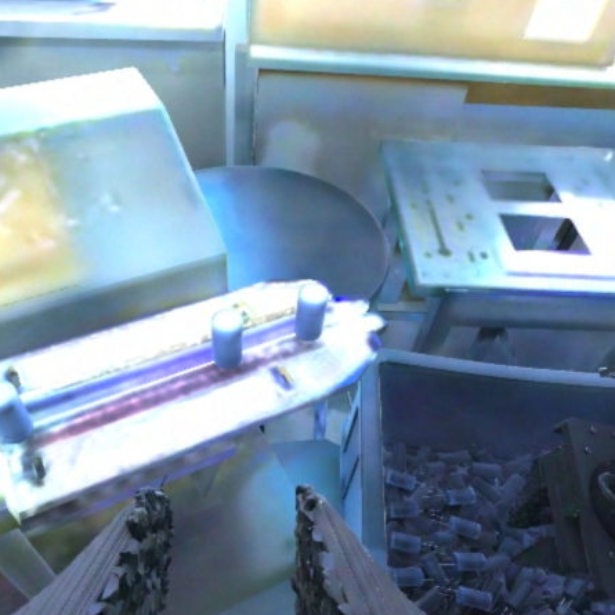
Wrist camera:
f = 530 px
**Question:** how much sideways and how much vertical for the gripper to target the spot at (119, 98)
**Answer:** 66 mm left / 59 mm up.

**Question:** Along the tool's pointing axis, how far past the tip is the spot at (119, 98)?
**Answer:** 240 mm.

